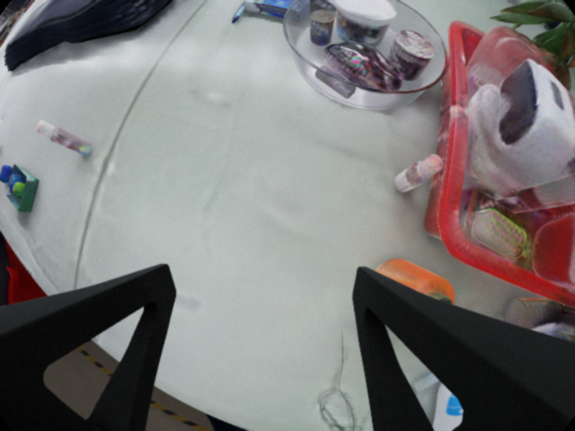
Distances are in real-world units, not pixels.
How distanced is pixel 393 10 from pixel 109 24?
504 mm

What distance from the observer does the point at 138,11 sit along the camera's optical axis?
0.855 ft

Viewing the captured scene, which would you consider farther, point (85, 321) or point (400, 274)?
point (400, 274)

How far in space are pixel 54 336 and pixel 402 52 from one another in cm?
32.9

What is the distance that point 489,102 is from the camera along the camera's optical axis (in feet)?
0.434

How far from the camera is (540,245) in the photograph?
0.602ft

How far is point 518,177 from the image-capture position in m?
0.128

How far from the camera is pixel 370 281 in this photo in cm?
6.4

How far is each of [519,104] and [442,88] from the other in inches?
6.81

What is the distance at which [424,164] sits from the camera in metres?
0.174

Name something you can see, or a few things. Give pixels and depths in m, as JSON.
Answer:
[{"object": "small rounded box", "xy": [491, 235], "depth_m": 0.147}]

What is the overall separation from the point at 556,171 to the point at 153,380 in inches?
9.80

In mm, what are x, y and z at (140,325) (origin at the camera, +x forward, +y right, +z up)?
(63, -48, -36)

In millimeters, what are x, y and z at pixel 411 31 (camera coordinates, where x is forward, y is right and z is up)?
(207, 151, 224)

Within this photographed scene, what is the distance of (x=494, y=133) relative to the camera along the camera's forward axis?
132 millimetres

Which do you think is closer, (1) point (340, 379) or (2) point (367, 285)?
(2) point (367, 285)

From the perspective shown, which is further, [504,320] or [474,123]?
[504,320]

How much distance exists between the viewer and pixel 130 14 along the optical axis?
264 mm
